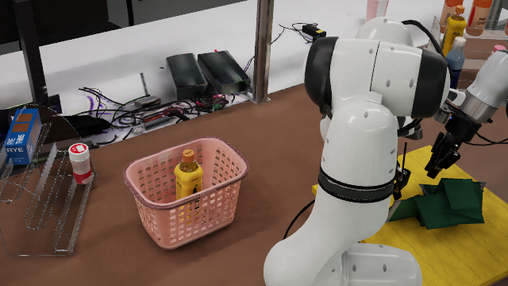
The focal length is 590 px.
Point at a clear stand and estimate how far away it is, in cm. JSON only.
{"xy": [51, 238], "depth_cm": 139.6}
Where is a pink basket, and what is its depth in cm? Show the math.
Position in the image: (166, 226)
Endpoints: (138, 211), (248, 164)
Span in pixels = √((248 - 138)² + (211 - 164)²) = 120 px
Physical span ≈ 29.4 cm
Distance from the camera = focal length · physical span / span in pixels = 590 · 29.4 / 120 = 144.6 cm
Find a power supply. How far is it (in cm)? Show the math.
Position in the image: (183, 81)
Endpoints: (170, 81), (201, 71)
Span in pixels = √((201 - 170)² + (81 - 71)²) = 33 px
Physical span ≈ 11.7 cm
Distance from the camera = focal length · physical span / span in pixels = 590 · 11.7 / 33 = 209.2 cm
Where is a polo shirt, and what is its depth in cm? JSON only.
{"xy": [440, 204], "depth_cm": 144.5}
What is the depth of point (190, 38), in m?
2.434
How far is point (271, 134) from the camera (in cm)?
189.4
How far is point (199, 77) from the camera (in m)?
2.066
